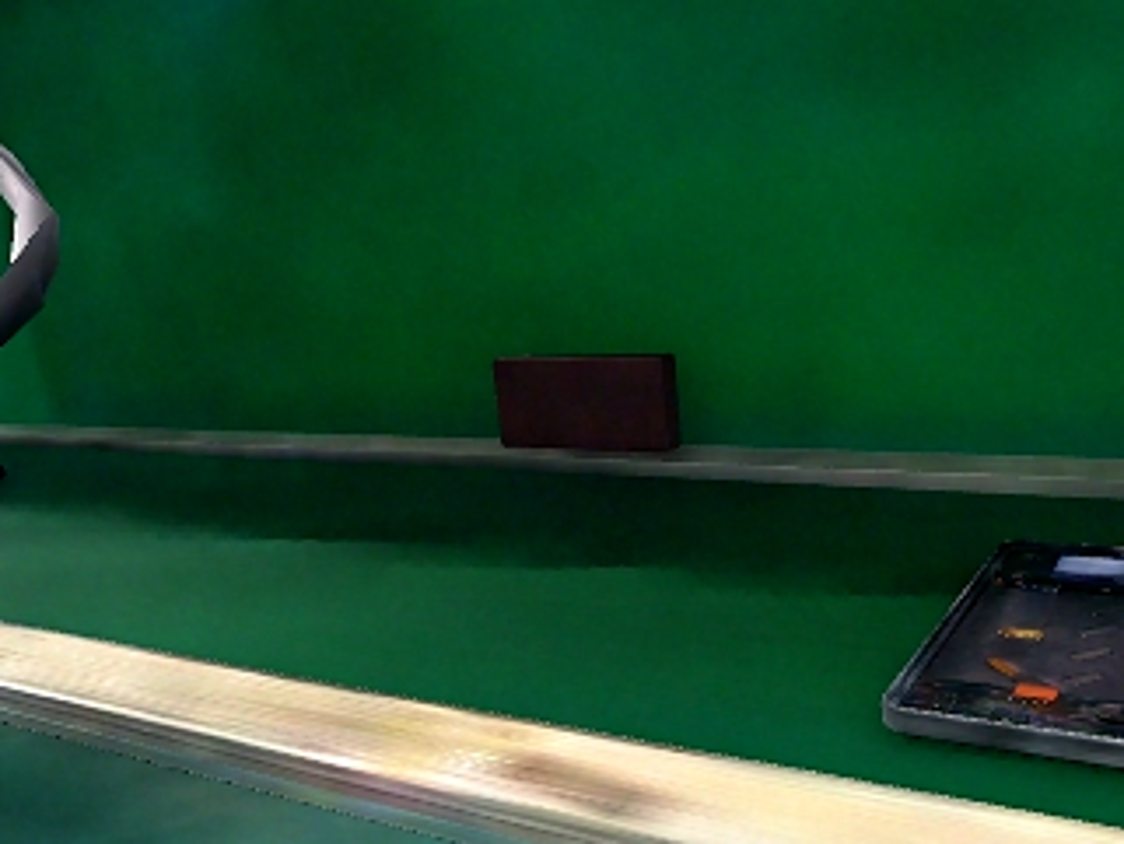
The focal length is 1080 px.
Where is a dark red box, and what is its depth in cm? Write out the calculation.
Position in the image: (597, 400)
Opposite edges: (588, 353), (588, 448)
Size in the image = 448 - 353 = 95 px
Physical size ≈ 6.3 cm
Depth = focal length × physical size / size in the image = 1080 × 6.3 / 95 = 71.6 cm
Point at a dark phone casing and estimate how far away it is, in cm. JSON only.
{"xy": [1027, 614], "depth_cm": 38.8}
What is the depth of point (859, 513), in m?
0.558
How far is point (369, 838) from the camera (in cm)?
27.3
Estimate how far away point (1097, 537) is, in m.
0.487
